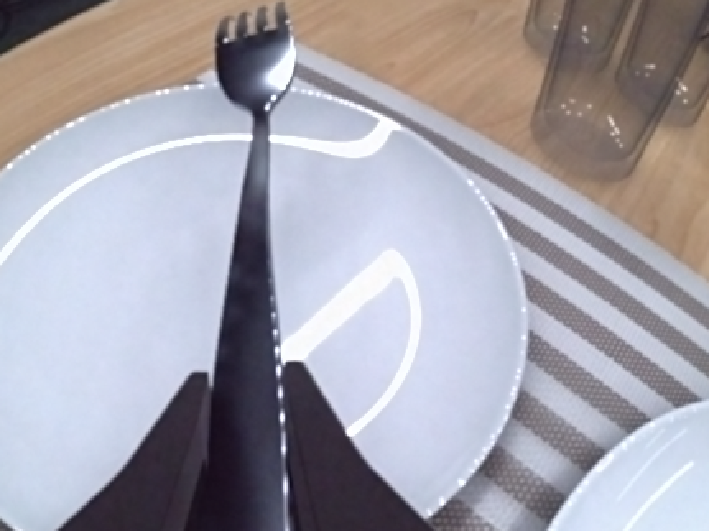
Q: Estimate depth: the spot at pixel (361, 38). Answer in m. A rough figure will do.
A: 0.32 meters.
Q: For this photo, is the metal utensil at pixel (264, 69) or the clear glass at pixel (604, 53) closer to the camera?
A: The metal utensil.
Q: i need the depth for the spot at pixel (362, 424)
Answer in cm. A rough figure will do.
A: 17 centimeters.
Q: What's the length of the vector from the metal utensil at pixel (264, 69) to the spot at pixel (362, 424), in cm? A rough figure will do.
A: 11 centimeters.
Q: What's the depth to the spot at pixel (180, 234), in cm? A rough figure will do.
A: 21 centimeters.
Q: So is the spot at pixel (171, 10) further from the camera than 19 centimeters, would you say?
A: Yes.
